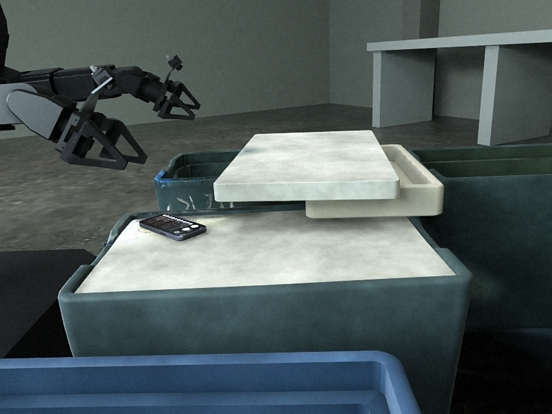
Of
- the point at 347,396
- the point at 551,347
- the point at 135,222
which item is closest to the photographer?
the point at 347,396

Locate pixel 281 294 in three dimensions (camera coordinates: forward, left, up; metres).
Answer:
(0.683, -0.007, -0.126)

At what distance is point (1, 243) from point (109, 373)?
195.4 centimetres

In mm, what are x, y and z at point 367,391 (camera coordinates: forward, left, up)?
(533, -102, -205)

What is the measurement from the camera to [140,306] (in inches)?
27.01

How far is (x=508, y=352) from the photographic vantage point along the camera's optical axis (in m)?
1.248

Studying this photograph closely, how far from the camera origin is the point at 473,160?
1.565 meters

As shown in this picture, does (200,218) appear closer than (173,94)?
Yes

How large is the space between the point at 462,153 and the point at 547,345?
62.0cm

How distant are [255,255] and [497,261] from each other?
2.507 feet

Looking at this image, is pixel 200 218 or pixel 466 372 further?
pixel 466 372

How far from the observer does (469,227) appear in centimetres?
123.8

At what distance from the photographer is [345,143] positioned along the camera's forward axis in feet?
3.929

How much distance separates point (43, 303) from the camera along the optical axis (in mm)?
1076

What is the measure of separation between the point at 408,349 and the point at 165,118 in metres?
0.781

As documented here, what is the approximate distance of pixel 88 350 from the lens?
71.3 centimetres

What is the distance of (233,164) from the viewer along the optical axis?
40.41 inches
